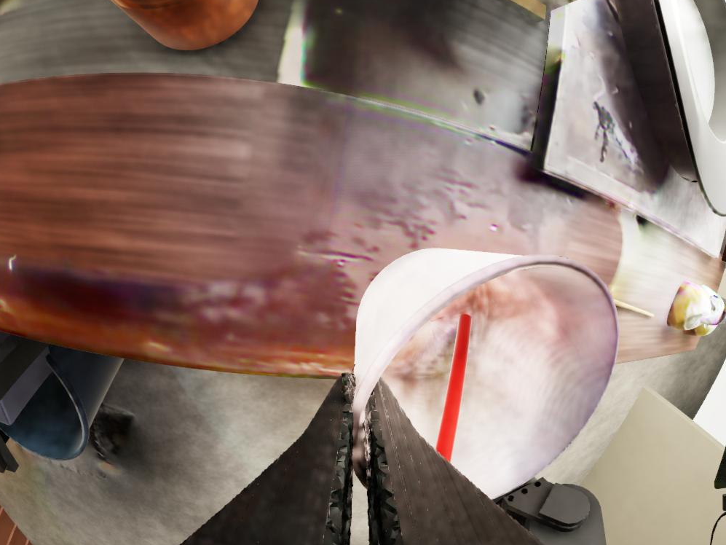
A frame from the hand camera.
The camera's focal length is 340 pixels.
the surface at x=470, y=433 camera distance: 125 mm.
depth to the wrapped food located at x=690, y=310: 320 mm.
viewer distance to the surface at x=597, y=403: 96 mm.
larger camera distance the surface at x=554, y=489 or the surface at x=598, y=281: The surface at x=554, y=489.
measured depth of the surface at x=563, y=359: 112 mm.
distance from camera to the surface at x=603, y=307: 86 mm.
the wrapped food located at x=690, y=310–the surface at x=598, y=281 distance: 462 mm.
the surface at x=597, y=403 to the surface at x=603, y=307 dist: 39 mm.
